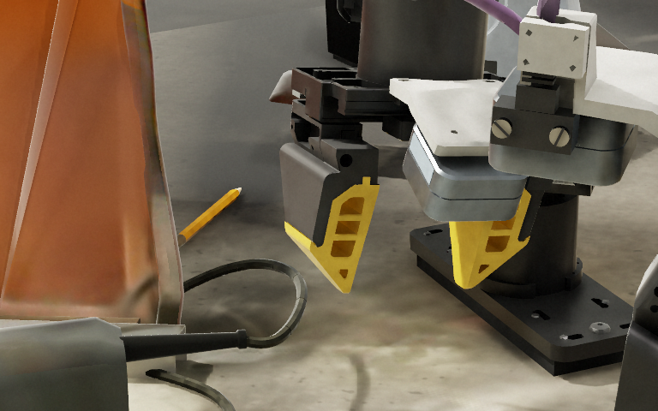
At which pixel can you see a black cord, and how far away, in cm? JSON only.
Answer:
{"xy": [297, 308], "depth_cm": 110.3}

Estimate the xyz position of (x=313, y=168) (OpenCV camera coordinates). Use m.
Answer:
(-0.007, -0.016, 0.864)

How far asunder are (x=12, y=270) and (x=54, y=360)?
0.159 meters

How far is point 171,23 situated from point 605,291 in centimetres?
75.0

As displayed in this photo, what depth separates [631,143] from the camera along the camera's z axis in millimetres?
612

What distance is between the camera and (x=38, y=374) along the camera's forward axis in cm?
102.6

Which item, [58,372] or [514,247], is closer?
[514,247]

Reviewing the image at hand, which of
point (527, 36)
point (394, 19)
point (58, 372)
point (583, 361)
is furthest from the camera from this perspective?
point (583, 361)

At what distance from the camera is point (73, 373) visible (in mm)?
1029

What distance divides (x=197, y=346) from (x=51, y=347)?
0.080 meters

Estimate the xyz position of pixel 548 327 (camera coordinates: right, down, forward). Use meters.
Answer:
(0.128, 0.071, 1.144)

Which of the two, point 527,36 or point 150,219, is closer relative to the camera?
point 527,36

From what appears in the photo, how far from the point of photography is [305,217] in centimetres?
87.3

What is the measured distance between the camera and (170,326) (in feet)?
3.760

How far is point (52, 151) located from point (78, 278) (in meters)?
0.080

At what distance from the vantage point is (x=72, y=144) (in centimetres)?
115.9

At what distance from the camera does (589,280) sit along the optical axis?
1207mm

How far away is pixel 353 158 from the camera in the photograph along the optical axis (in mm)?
851

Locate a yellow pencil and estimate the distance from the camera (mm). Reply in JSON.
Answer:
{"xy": [224, 204], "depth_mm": 1381}
